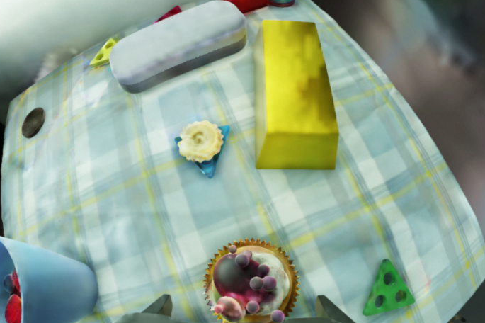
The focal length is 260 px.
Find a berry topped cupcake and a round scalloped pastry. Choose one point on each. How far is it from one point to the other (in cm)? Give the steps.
Berry topped cupcake: at (263, 291), depth ≈ 14.5 cm
Round scalloped pastry: at (197, 147), depth ≈ 21.7 cm
Difference across the image ≈ 11.0 cm
Depth difference = 21.7 - 14.5 = 7.2 cm
Straight-line distance = √(difference across the image² + depth difference²) = √(11.0² + 7.2²) = 13.1 cm
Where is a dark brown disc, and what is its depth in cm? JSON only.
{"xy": [35, 117], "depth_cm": 24.9}
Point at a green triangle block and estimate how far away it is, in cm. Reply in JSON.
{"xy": [389, 292], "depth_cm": 18.9}
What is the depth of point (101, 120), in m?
0.25
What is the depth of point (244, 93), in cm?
25.2
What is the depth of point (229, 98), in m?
0.25
